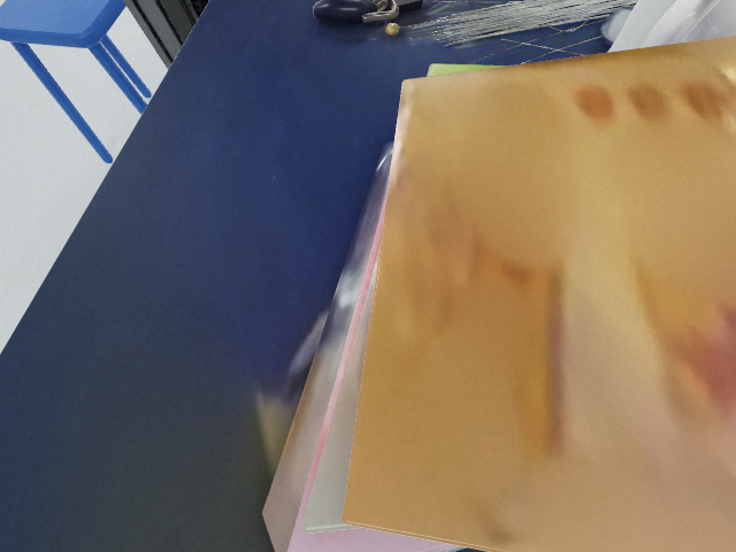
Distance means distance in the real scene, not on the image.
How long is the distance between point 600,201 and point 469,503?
0.396ft

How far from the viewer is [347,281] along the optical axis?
232 millimetres

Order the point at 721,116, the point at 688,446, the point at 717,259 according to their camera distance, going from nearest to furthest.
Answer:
the point at 688,446 < the point at 717,259 < the point at 721,116

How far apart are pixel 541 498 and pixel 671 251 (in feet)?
0.33

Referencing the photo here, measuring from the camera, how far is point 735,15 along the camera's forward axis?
20.1 centimetres

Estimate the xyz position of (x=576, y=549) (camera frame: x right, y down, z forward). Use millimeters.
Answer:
(58, 76, 98)

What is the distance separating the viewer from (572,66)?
172 millimetres

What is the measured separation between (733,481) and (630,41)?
280 millimetres

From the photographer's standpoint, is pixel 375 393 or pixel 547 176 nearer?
pixel 375 393

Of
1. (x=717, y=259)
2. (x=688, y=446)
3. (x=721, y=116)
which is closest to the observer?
(x=688, y=446)

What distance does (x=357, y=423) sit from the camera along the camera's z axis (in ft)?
0.39

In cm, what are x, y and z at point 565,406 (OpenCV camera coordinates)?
(6.3, 4.2, 11.3)

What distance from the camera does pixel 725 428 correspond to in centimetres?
10.4

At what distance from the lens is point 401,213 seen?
151 millimetres

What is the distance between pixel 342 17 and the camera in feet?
1.14

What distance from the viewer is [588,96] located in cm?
16.3

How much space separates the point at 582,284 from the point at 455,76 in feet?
0.40

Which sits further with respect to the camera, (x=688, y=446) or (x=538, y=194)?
(x=538, y=194)

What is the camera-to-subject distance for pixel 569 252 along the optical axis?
133mm

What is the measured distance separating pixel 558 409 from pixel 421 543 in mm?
82

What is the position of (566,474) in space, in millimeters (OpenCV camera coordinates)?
(59, 59, 105)

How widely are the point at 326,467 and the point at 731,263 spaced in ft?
0.54

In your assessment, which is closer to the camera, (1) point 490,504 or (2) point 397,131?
(1) point 490,504
